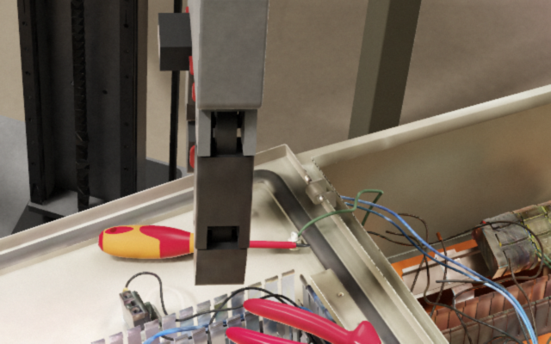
How far from the camera would you say the red handled cutting pliers located at (301, 320) is? Tell me briefly.
Answer:
Maybe 4.3 feet.
So how far away from us is the spot at (23, 209) in this picture? Tell me briefly.
Answer:
That's 7.2 feet.
The spot at (33, 205) and the spot at (178, 143): which of them is farther from the lens? Tell me briefly.
Answer:
The spot at (178, 143) is deeper.
Say the depth of the spot at (89, 206). Tell me briefly.
Answer:
The spot at (89, 206) sits about 6.9 feet away.
Measure how far the red handled cutting pliers located at (301, 320) and the spot at (23, 209) are from each other. Tell me briefly.
Answer:
Just about 3.1 feet.
how far away is the spot at (182, 285) from the spot at (33, 205)
Tell me briefly.
Answer:
I get 2.4 feet.
Can you tell if the spot at (299, 9) is closer to the camera than the spot at (182, 285)?
Answer:
nope
